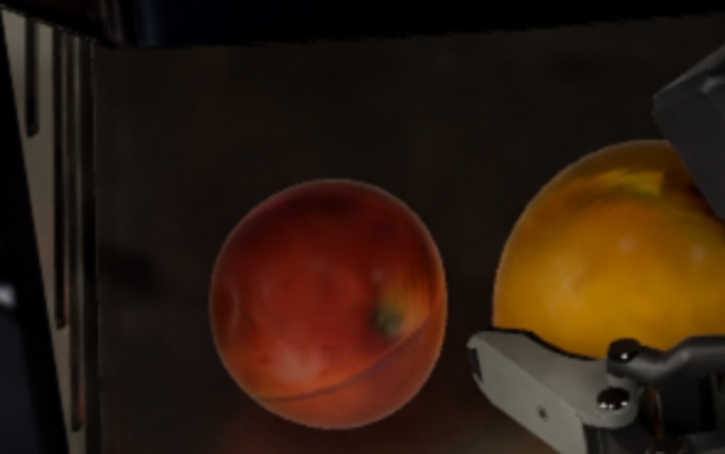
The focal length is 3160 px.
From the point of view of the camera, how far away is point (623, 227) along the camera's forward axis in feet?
2.551

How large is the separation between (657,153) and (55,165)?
0.153 meters

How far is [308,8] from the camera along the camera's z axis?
62.7 cm

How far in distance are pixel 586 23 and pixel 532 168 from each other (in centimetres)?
28.1

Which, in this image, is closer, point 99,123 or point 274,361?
point 274,361

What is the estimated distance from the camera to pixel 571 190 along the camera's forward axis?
791 mm

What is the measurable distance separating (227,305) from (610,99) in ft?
0.553

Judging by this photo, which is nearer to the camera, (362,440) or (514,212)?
(362,440)

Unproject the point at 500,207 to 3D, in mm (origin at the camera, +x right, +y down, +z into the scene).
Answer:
(39, -6, 901)

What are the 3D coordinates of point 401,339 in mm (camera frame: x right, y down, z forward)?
(10, 29, 801)

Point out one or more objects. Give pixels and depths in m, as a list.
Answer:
- red fruit (352, 288): 0.795 m

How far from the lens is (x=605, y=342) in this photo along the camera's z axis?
776 millimetres

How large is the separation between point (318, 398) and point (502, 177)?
0.131 metres

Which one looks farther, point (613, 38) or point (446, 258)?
point (613, 38)

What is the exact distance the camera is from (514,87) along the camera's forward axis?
93.9 centimetres

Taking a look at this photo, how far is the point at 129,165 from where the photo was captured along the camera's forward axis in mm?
921

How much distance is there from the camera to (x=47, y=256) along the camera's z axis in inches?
29.84

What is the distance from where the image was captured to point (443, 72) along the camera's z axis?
0.945m
